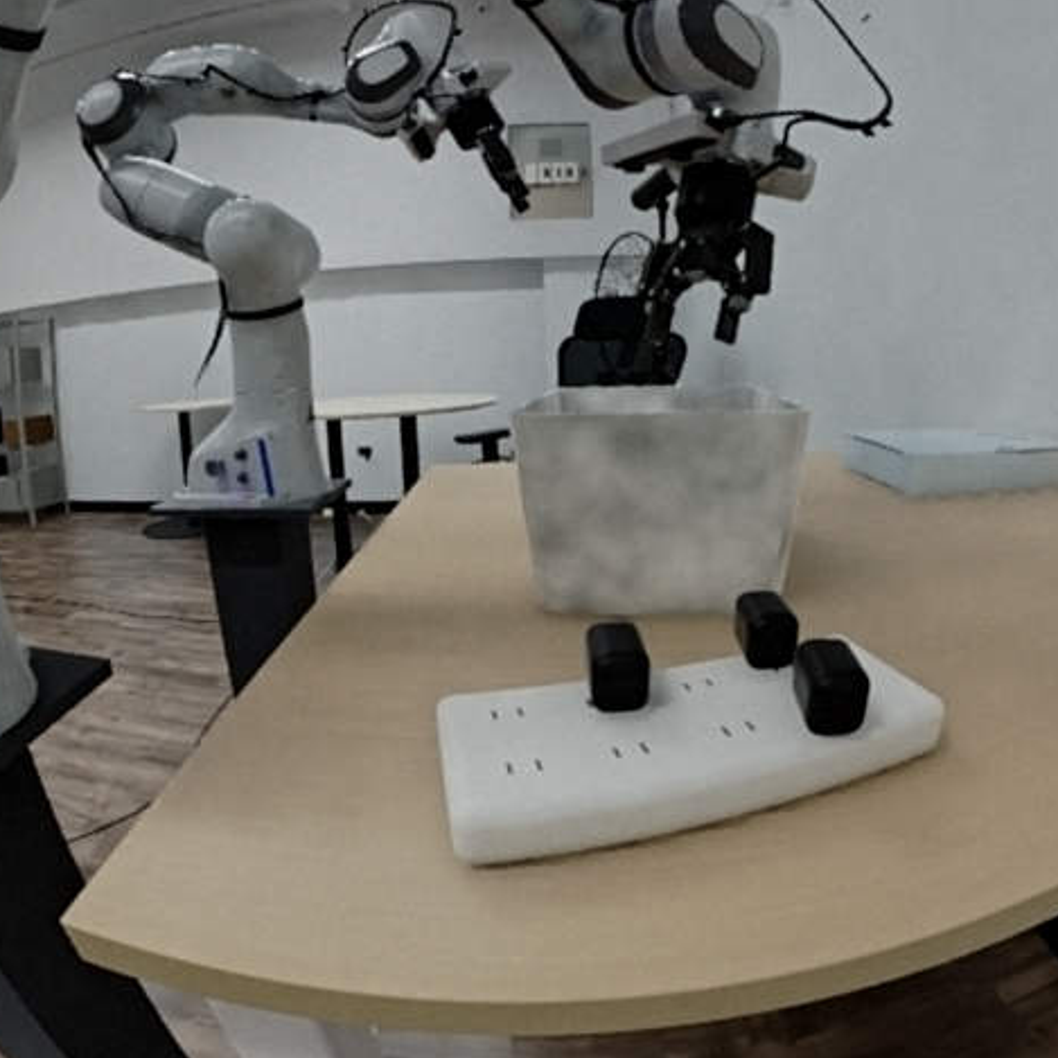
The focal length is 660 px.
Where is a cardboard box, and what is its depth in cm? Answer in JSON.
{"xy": [946, 450], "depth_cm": 77.8}
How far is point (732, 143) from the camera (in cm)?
52.9
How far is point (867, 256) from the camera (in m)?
1.481
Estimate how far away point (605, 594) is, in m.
0.472
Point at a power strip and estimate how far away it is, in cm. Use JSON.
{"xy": [603, 768], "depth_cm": 24.1}
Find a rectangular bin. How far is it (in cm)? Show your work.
Pixel: (623, 477)
Endpoints: (521, 500), (798, 500)
Size in pixels = 798 − 521 = 277 px
True size ≈ 19.9 cm
Depth = focal length × true size ÷ size in pixels = 660 × 19.9 ÷ 277 = 47.4 cm
